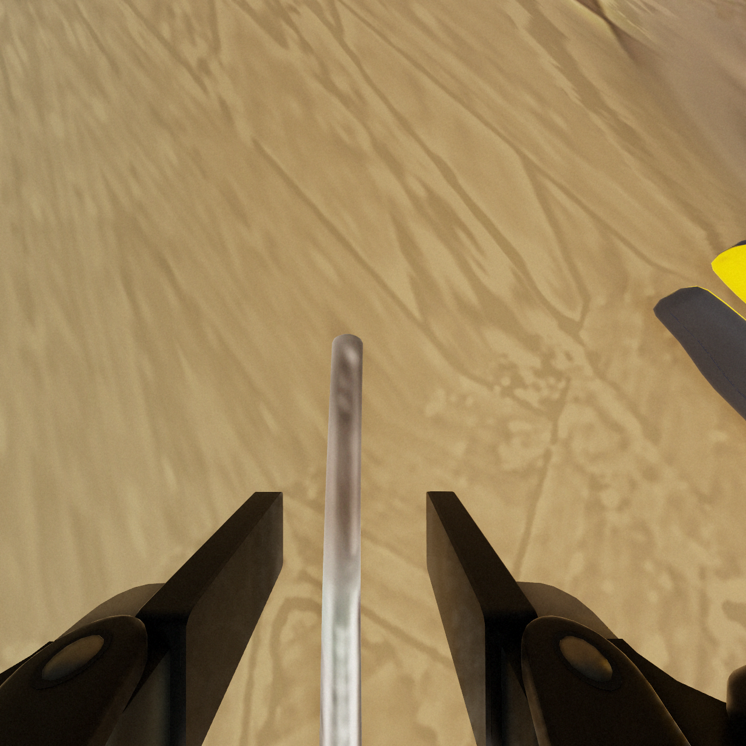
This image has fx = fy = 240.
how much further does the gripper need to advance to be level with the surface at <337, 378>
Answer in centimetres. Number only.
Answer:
1.3
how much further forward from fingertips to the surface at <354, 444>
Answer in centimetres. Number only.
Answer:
0.9
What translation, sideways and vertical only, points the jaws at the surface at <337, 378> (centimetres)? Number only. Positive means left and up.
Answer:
[0.7, 4.4]
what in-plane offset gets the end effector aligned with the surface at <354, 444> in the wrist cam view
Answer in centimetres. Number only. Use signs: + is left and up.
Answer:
[0.1, 2.2]
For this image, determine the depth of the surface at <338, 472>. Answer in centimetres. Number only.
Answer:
8.0
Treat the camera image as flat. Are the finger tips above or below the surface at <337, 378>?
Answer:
below
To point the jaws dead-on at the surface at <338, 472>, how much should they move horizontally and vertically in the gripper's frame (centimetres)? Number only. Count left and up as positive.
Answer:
[0.6, 1.4]
